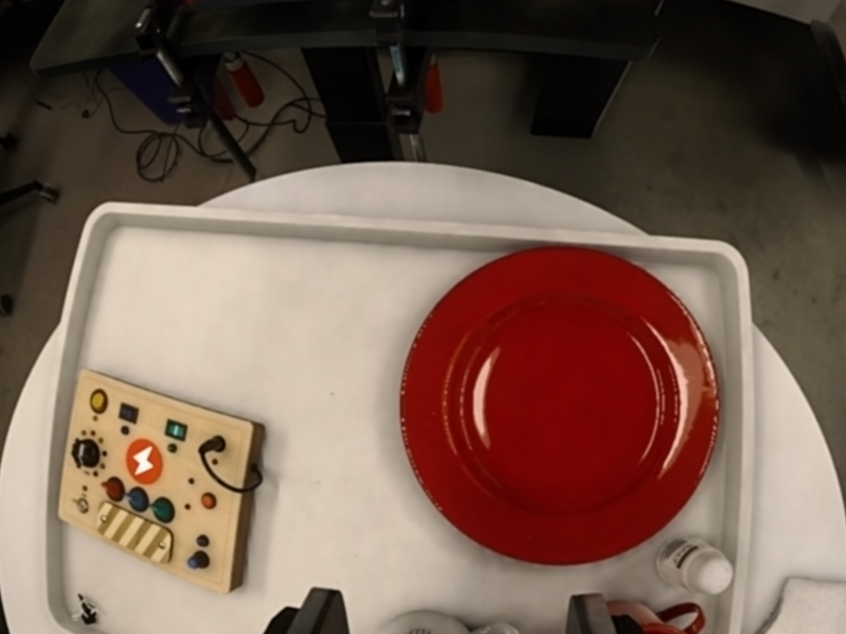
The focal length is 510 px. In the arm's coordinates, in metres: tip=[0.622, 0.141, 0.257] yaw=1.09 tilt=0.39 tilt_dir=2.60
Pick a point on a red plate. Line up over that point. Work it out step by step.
Red plate: pixel (581, 399)
Going straight down, the gripper lands at: (466, 491)
Offset right in the picture ≈ 0.091 m
Offset up in the picture ≈ 0.071 m
Picture right, in the arm's axes = (cos(yaw), sin(yaw)) = (cos(1.09), sin(1.09)) = (0.462, 0.887)
Picture up, in the arm's axes = (-sin(yaw), cos(yaw)) = (-0.887, 0.462)
Move = offset right × picture right + offset up × picture up = 0.091 × (0.462, 0.887) + 0.071 × (-0.887, 0.462) = (-0.021, 0.114) m
Target = tip + move = (0.622, 0.141) + (-0.021, 0.114) = (0.601, 0.255) m
Length of the move = √((-0.021)² + 0.114²) = 0.116 m
Lined up already (within 0.02 m)? 0.116 ≥ 0.02, so no
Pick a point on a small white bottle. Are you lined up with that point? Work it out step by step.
Small white bottle: pixel (693, 572)
Going straight down, the gripper lands at: (466, 491)
Offset right in the picture ≈ 0.162 m
Offset up in the picture ≈ -0.067 m
Picture right, in the arm's axes = (cos(yaw), sin(yaw)) = (cos(1.09), sin(1.09)) = (0.462, 0.887)
Picture up, in the arm's axes = (-sin(yaw), cos(yaw)) = (-0.887, 0.462)
Move = offset right × picture right + offset up × picture up = 0.162 × (0.462, 0.887) + (-0.067) × (-0.887, 0.462) = (0.134, 0.113) m
Target = tip + move = (0.622, 0.141) + (0.134, 0.113) = (0.756, 0.254) m
Length of the move = √(0.134² + 0.113²) = 0.175 m
Lined up (within 0.02 m)? 0.175 ≥ 0.02, so no
